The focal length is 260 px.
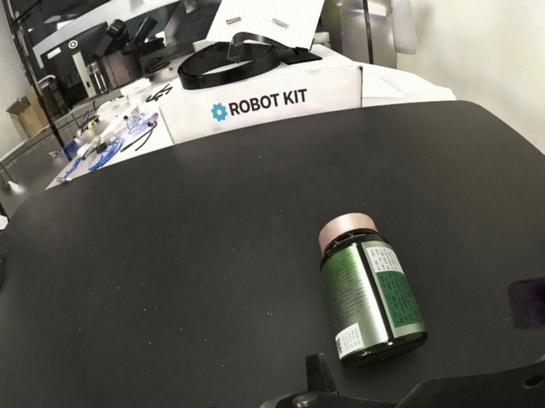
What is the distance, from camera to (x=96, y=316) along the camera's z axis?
0.752 feet

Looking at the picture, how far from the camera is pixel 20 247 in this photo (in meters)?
0.354

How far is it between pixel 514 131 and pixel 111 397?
0.771 metres

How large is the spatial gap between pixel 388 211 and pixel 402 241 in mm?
45

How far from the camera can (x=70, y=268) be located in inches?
11.48

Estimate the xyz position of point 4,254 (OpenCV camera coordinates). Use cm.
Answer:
(-62.0, 11.7, 34.8)

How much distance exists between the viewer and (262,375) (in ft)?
0.570

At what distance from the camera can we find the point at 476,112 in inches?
16.59

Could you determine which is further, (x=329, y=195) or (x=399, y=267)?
(x=329, y=195)

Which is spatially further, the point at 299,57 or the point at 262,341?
the point at 299,57

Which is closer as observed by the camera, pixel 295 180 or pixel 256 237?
pixel 256 237

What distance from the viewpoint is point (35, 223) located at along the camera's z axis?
40.5 cm

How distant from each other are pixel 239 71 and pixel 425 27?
5.221ft

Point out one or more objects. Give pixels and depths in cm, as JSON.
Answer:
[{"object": "green bottle", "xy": [375, 314], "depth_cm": 13.7}]

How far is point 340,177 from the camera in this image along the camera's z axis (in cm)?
33.2

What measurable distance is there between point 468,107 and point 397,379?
0.585 m

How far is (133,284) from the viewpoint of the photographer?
10.19 inches

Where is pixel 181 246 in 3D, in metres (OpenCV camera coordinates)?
(-0.110, 0.051, 0.291)
